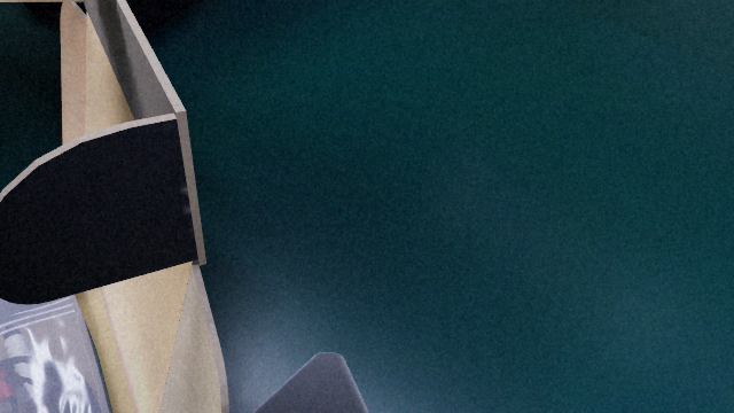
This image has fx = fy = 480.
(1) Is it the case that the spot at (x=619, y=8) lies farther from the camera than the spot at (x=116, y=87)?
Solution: Yes
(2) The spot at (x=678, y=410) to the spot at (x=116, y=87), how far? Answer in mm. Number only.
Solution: 226
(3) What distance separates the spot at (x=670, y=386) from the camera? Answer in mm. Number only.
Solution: 194
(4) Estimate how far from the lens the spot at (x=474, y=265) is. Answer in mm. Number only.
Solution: 228
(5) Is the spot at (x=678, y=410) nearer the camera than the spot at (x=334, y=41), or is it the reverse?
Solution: spot at (x=678, y=410)
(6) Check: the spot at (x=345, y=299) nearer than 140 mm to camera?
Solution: No
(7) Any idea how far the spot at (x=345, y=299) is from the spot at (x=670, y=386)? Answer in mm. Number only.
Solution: 138
